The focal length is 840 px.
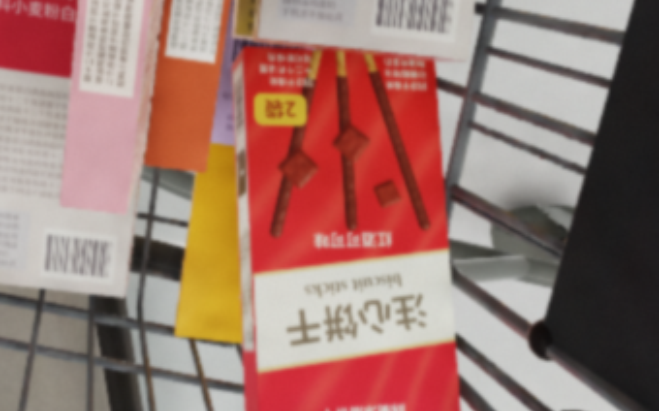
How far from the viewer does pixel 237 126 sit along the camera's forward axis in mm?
330

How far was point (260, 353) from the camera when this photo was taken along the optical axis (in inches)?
11.95

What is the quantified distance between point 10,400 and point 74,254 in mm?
361

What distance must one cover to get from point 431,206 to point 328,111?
0.06 meters

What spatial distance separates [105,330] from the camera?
74.8cm

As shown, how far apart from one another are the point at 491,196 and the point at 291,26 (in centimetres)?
55.6

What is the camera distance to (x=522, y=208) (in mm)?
822

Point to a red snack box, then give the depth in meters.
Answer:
(328, 154), 0.324 meters

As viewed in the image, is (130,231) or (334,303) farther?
(130,231)

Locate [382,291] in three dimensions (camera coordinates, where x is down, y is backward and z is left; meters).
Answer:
(0.033, -0.322, -0.020)

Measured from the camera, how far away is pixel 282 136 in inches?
12.56

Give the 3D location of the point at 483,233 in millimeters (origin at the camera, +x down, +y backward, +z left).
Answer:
(28, -843, -151)

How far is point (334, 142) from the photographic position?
32.5cm

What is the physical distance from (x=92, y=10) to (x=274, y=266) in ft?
0.37

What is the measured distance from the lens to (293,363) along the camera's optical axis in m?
0.31

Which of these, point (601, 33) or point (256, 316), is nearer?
point (601, 33)

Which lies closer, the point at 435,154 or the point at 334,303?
the point at 334,303

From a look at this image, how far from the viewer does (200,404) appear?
89.7cm
